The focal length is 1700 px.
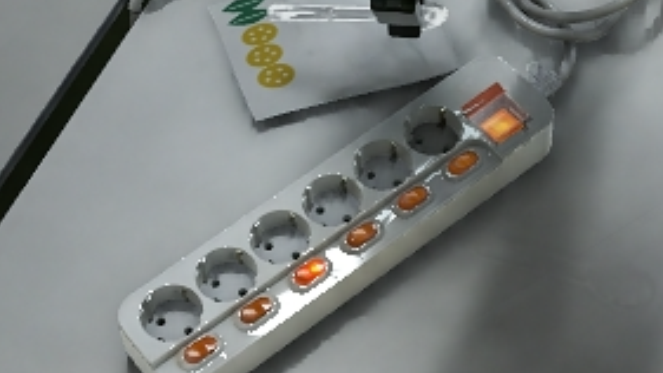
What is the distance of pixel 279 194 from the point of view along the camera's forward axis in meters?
1.087

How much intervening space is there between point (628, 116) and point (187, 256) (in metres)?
0.318

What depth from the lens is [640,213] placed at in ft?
3.646

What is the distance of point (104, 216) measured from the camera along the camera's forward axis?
44.55 inches

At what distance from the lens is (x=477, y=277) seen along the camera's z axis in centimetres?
109.2

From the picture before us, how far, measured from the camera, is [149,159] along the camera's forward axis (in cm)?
115.4

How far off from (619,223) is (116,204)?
0.332m

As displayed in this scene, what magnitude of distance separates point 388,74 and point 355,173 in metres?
0.100

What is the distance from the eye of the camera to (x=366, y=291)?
3.578ft

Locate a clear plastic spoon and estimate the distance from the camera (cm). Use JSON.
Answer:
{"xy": [286, 15], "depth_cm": 113.8}

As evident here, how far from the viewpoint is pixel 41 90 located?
1190 millimetres

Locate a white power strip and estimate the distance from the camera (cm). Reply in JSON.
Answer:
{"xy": [362, 218], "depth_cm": 107.7}

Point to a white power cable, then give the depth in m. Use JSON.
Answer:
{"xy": [572, 36], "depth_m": 1.171}

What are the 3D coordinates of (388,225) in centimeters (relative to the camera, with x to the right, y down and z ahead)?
(3.6, 2.5, 107.6)

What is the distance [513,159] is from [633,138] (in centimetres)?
9.6

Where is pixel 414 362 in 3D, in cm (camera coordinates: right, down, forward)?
(5.1, 10.9, 106.2)

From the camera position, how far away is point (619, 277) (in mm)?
1087
